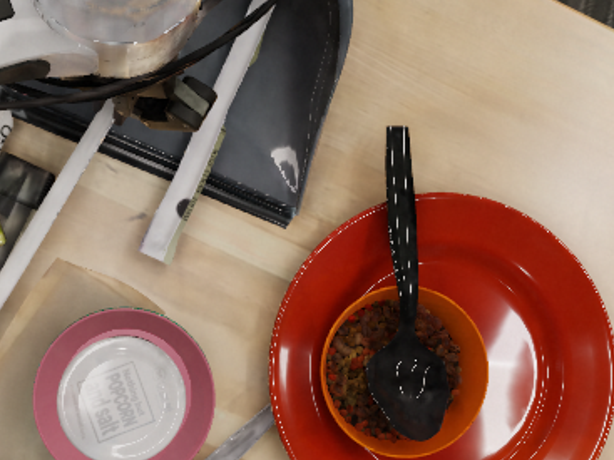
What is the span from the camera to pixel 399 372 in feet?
2.343

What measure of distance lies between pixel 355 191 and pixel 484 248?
0.104 metres

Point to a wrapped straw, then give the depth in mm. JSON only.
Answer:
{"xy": [40, 230], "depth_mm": 669}

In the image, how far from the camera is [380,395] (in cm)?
69.6

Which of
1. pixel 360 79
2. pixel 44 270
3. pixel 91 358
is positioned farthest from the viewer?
pixel 360 79

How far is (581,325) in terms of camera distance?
29.82 inches

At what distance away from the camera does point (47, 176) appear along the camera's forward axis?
70.8 cm

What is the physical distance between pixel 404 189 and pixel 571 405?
20.4 centimetres

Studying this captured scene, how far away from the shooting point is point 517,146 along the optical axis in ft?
2.577

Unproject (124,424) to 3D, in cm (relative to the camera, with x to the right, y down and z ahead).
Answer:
(-11.2, 11.9, 61.4)

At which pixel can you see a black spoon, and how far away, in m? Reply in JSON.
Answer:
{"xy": [409, 392], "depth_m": 0.707}

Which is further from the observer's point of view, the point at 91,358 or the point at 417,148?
the point at 417,148

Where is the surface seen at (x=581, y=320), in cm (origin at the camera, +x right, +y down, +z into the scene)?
(20.3, 6.7, 75.7)

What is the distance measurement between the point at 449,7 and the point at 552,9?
83 mm

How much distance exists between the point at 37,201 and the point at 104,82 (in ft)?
0.616

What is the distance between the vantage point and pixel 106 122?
68.4cm

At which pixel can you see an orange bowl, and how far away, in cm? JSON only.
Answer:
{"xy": [472, 368], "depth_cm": 72.7}

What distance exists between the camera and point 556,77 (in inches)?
31.34

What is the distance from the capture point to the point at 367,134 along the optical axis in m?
0.767

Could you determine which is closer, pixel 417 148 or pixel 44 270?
pixel 44 270

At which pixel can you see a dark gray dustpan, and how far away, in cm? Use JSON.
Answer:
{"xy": [295, 89], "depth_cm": 75.8}
